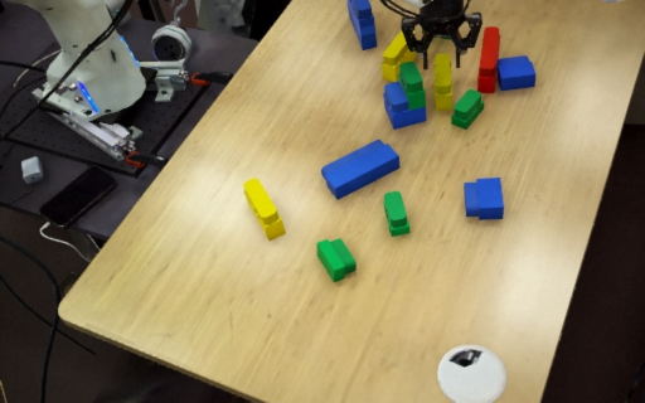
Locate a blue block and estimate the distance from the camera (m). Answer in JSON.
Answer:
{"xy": [378, 155], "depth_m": 1.239}

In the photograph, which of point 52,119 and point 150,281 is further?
point 52,119

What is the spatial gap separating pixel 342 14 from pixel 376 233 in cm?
61.3

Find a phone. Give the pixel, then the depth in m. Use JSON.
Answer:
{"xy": [73, 200], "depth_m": 1.374}

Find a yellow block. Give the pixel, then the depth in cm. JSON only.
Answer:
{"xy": [444, 100], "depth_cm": 131.2}

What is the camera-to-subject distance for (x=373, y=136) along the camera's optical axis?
1315 mm

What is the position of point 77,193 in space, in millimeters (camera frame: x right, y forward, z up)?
(-477, 1386, 16)

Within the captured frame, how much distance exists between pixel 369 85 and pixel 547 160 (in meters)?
0.383

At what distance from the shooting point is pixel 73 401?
6.263 feet

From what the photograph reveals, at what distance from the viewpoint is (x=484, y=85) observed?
132.9 cm

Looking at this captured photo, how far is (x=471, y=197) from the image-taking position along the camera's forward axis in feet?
3.783

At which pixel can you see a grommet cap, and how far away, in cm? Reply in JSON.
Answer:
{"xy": [485, 383], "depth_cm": 97.8}

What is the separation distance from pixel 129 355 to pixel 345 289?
1.075 meters

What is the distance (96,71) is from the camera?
138.5cm

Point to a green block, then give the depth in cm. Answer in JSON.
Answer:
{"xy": [333, 260], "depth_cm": 111.1}

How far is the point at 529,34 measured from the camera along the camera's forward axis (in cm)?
143.3

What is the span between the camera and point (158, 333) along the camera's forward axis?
3.647 feet

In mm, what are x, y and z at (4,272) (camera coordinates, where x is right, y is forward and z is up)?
(-998, 2233, -223)

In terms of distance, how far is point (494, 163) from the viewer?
123.1 centimetres

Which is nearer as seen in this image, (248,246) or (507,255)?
(507,255)

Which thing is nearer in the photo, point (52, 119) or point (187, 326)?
point (187, 326)

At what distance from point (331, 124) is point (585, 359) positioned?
3.068 ft
